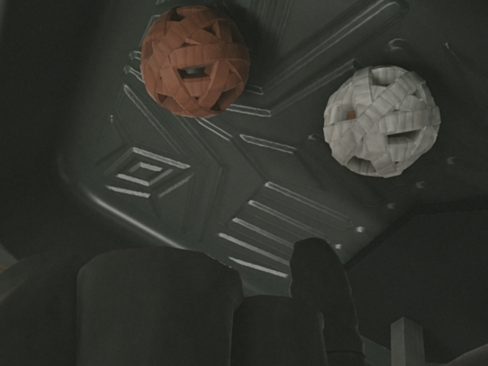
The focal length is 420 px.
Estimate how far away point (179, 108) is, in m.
0.161
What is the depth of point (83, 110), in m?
0.221
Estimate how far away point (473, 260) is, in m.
0.209
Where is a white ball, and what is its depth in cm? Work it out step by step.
Pixel: (403, 108)
Opposite edges: (338, 162), (424, 79)
Apparent size = √((424 - 338)² + (162 - 79)²) = 120 px
Actual size ≈ 4.1 cm
Distance from the camera = focal length × actual size / apparent size = 420 × 4.1 / 120 = 14.3 cm
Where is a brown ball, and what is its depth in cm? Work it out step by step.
Pixel: (210, 57)
Opposite edges: (192, 117), (198, 5)
Apparent size = √((198 - 192)² + (117 - 5)²) = 112 px
Actual size ≈ 4.0 cm
Distance from the camera = focal length × actual size / apparent size = 420 × 4.0 / 112 = 15.0 cm
